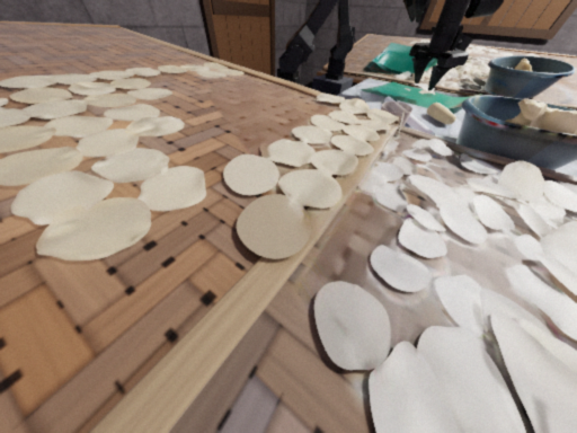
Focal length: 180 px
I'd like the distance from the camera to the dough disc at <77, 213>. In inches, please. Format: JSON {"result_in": 5.1}
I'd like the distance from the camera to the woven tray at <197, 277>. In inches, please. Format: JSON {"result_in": 4.5}
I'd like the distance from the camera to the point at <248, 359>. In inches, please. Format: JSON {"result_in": 4.2}
